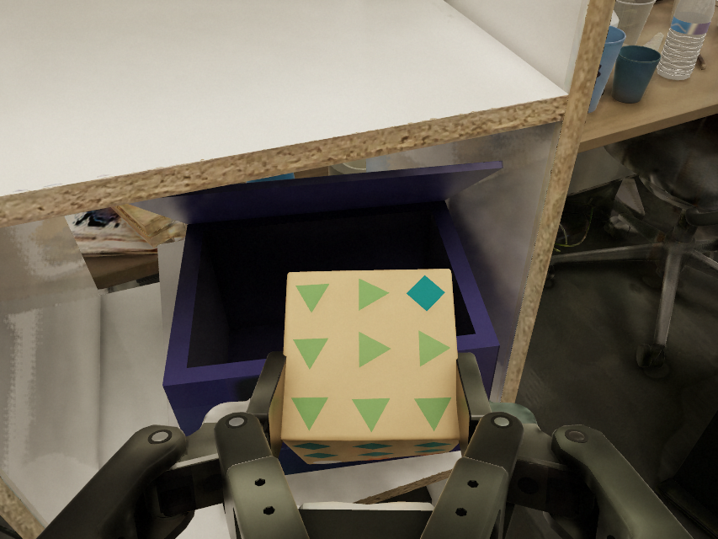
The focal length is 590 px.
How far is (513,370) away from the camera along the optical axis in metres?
0.382

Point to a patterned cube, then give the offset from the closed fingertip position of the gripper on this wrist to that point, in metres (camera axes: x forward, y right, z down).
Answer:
[401,349], offset (-0.014, 0.009, -0.010)

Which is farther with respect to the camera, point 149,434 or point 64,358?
point 64,358

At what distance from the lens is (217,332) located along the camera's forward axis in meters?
0.406

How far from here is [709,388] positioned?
1435mm

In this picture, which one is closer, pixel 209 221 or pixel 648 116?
pixel 209 221

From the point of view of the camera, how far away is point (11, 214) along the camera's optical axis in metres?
0.211

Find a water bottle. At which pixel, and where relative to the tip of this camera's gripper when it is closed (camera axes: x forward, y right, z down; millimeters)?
(680, 51), offset (878, 602, -447)

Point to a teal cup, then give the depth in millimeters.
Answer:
(635, 59), 1055 millimeters

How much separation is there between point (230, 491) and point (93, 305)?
485mm

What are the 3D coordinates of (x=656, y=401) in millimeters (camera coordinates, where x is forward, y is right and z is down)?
(1413, 731, 324)

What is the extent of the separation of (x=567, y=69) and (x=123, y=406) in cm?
43.2

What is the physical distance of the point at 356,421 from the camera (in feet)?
0.599

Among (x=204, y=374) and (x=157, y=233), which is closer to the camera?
(x=204, y=374)

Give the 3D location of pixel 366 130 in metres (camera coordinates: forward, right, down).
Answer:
(0.233, 0.003, -0.055)

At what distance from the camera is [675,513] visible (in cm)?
120.8

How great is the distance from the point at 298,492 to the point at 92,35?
1.075 ft

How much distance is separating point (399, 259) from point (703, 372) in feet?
4.506

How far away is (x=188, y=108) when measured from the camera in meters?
0.251

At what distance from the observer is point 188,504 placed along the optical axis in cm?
15.3
